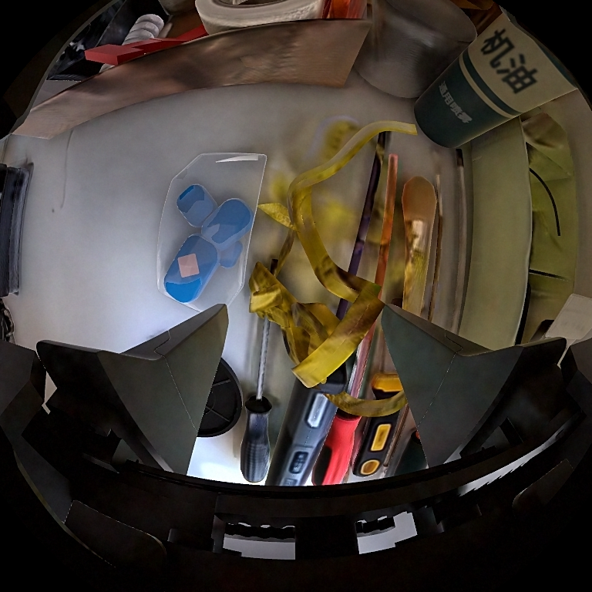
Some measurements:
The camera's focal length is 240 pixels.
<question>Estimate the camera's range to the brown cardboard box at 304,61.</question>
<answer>0.098 meters.</answer>
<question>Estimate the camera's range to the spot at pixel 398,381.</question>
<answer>0.161 meters.</answer>
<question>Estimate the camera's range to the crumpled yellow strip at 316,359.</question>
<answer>0.102 meters.</answer>
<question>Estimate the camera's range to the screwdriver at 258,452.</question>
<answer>0.159 meters.</answer>
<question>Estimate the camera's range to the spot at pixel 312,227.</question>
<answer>0.122 meters.</answer>
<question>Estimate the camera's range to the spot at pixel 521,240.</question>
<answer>0.100 meters.</answer>
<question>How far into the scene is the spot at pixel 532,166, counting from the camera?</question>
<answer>0.106 meters.</answer>
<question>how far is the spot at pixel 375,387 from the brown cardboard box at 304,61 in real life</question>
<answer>0.221 meters.</answer>
